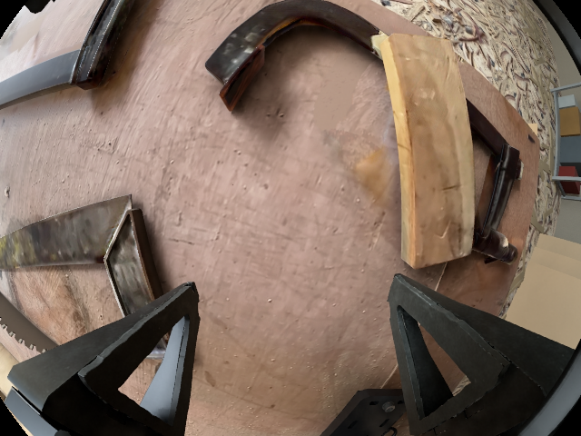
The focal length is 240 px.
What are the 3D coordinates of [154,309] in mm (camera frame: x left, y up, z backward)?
(45, -30, -65)

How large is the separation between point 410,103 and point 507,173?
0.469 feet

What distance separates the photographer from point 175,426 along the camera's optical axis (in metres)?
0.054

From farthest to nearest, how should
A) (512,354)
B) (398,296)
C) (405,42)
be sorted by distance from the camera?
(405,42) → (398,296) → (512,354)

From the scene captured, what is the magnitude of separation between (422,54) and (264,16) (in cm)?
11.2

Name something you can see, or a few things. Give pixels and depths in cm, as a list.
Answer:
- wooden block (447, 219): 14.3 cm
- dark metal try square (112, 242): 13.3 cm

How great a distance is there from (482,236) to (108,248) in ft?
1.005

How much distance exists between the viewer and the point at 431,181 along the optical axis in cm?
13.7

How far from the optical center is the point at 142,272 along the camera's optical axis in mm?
142

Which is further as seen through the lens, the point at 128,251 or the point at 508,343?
the point at 128,251

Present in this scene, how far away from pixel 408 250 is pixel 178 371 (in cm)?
16.1

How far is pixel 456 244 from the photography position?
0.148 m

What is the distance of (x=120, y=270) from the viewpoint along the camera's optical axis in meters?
0.140

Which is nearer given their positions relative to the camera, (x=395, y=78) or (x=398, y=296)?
(x=398, y=296)

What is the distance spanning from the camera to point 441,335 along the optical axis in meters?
0.051

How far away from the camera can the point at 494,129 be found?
15.4cm

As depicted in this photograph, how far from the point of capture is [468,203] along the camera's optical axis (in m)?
0.141

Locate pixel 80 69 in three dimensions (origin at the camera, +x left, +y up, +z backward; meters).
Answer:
(0.164, 0.116, -0.104)
